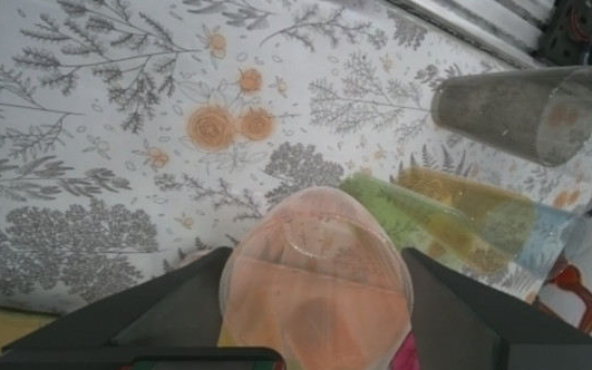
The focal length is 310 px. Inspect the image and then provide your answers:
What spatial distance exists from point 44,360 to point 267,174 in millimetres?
269

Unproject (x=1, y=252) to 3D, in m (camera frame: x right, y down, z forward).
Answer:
(-0.238, 0.057, 0.275)

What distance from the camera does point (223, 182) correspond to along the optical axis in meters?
0.315

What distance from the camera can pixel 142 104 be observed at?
27.4cm

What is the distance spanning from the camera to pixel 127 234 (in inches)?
11.88

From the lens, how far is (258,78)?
0.970 feet

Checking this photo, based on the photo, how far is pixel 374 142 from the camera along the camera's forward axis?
1.169ft

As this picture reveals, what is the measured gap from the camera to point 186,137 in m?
0.292

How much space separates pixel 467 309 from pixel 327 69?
0.279 m

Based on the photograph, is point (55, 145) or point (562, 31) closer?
point (55, 145)

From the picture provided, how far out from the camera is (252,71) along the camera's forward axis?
29.3 centimetres

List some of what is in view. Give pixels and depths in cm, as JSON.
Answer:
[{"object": "large dark grey glass", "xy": [550, 125], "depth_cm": 29.6}, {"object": "small salmon pink glass", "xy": [292, 293], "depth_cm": 17.9}]

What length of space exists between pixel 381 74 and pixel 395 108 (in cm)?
4.2

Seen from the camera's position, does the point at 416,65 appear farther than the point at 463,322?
Yes

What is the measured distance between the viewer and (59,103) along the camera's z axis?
25.7cm

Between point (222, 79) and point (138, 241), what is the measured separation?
0.169 m

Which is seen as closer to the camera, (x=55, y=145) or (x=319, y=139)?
(x=55, y=145)

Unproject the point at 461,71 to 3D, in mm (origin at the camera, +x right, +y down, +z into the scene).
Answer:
(199, -134, 365)
